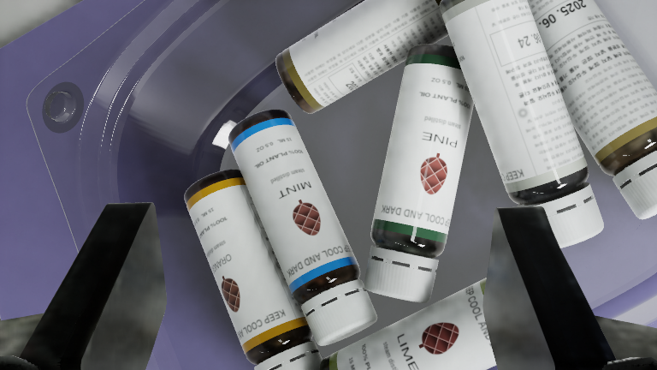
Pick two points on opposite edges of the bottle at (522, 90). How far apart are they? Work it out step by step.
True size ≈ 2.3 cm
Edges: (475, 107), (556, 78)
Size in the image = √((556 − 475)² + (107 − 78)²) = 86 px
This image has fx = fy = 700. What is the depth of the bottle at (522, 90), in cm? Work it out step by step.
Distance from the camera = focal length × true size / size in the image = 700 × 2.3 / 86 = 18.7 cm
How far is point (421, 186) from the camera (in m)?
0.208
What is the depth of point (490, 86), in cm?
19.4
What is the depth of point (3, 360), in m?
0.076
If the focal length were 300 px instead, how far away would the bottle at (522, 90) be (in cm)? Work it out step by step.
Distance from the camera = focal length × true size / size in the image = 300 × 2.3 / 86 = 8.0 cm
